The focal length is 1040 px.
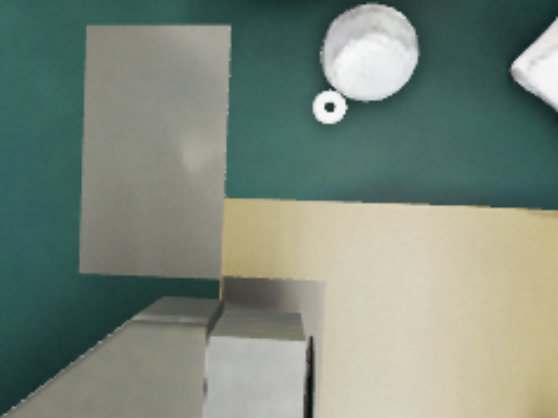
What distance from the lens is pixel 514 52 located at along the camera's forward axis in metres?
0.541

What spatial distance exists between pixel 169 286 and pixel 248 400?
140 millimetres

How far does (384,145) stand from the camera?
54.0cm

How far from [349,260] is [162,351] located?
0.154 m

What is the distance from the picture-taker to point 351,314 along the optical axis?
1.760ft

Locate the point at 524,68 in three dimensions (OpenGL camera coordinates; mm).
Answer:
(113, 65, -523)

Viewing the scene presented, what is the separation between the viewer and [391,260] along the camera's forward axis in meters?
0.537

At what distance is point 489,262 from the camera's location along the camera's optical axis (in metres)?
0.537

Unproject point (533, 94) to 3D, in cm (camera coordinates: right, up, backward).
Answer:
(12.1, 5.5, -54.0)

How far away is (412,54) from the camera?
53.0 cm

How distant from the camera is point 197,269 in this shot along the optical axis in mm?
539

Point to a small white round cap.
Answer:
[386, 54]

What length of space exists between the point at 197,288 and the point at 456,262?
129 mm

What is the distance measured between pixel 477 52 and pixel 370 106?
0.057 m

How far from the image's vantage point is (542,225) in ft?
1.762
